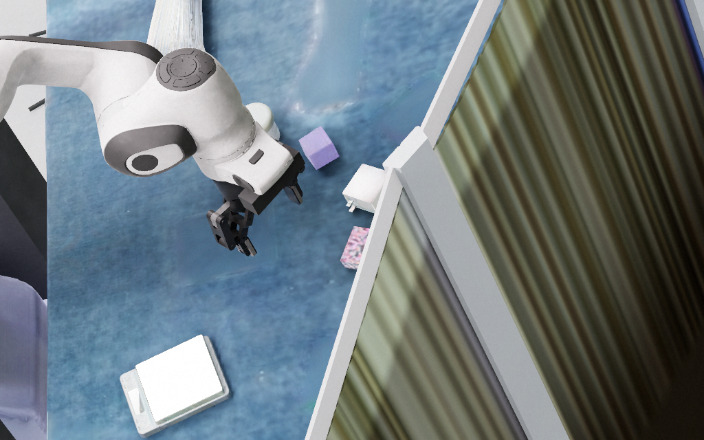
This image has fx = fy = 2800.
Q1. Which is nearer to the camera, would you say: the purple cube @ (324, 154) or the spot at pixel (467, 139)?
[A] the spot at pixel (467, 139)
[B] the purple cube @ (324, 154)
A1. A

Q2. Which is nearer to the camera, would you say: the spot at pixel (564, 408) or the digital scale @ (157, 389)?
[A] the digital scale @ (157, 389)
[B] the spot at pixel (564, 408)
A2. B

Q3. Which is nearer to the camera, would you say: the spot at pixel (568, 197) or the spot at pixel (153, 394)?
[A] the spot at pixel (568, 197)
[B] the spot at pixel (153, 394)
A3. A

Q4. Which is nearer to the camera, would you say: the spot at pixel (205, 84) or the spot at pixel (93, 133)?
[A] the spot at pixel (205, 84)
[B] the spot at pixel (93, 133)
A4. A

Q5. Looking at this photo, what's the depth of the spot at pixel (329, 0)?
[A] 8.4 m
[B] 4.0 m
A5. B

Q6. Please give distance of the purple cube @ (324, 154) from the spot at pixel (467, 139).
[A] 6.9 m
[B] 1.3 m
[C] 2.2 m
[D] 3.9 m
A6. B

